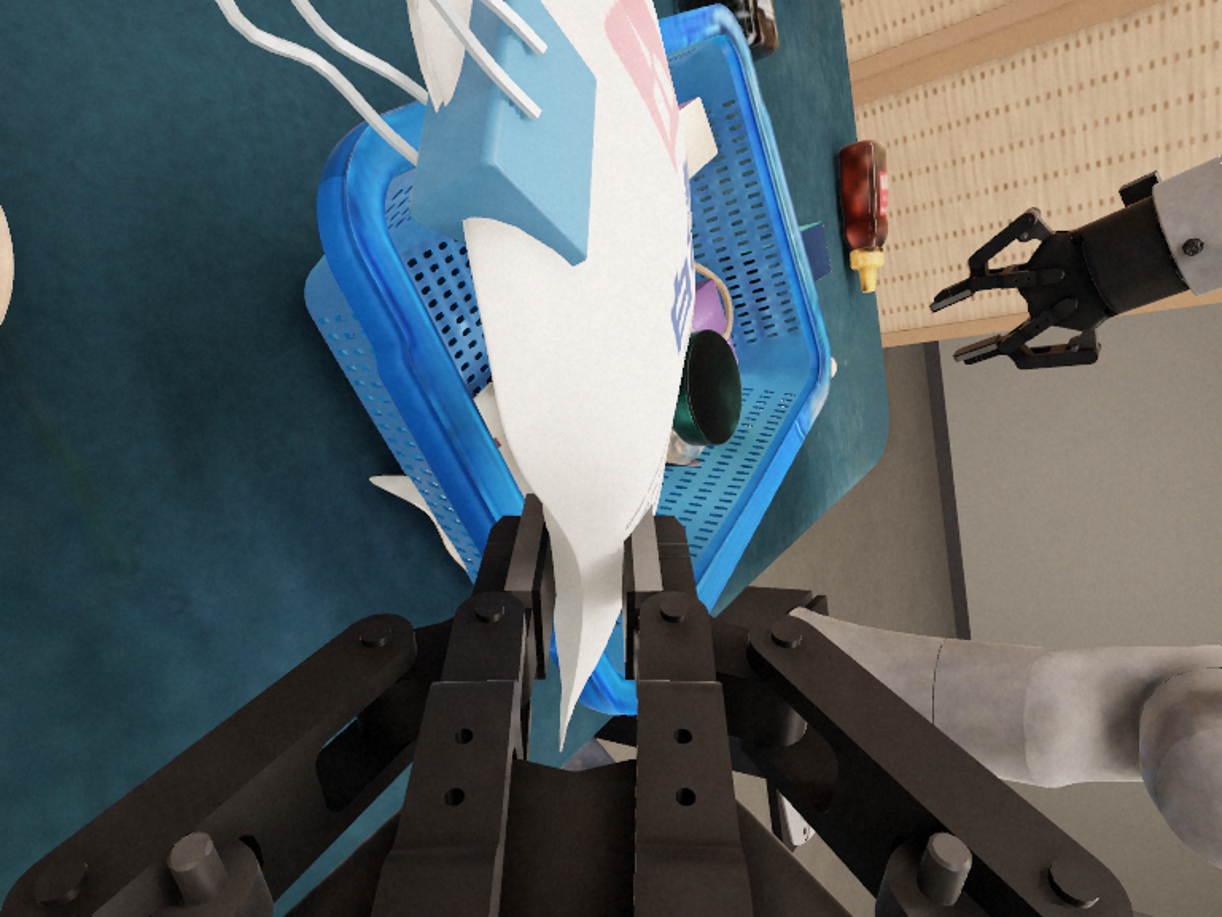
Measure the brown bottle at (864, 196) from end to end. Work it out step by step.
Physical span ≈ 12.4 cm
Edges: (861, 140), (867, 246)
Span in the image = √((867 − 861)² + (246 − 140)²) = 106 px
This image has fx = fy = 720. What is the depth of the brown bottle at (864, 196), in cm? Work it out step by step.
Distance = focal length × physical span / span in the image = 720 × 12.4 / 106 = 84.2 cm
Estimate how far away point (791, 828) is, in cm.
67.7
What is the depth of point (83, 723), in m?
0.247
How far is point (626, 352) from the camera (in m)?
0.105
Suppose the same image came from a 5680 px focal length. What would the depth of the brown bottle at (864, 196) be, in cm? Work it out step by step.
Distance = focal length × physical span / span in the image = 5680 × 12.4 / 106 = 664.5 cm
